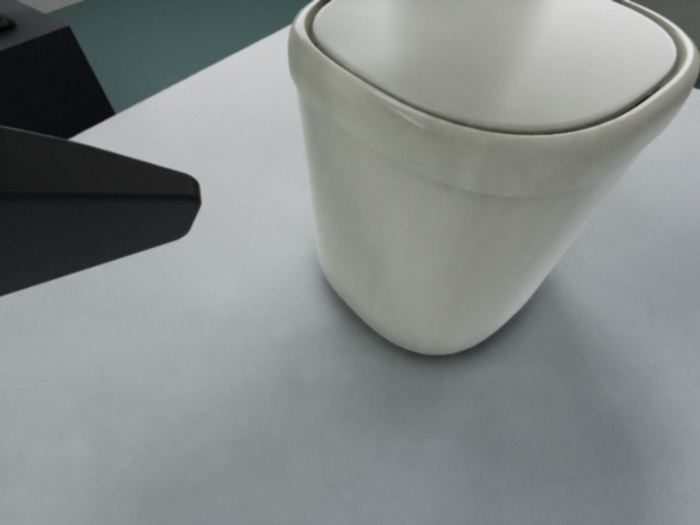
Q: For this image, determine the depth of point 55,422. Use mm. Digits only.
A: 185
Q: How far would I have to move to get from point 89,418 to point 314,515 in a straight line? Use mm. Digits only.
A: 116
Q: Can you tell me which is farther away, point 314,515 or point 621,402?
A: point 621,402
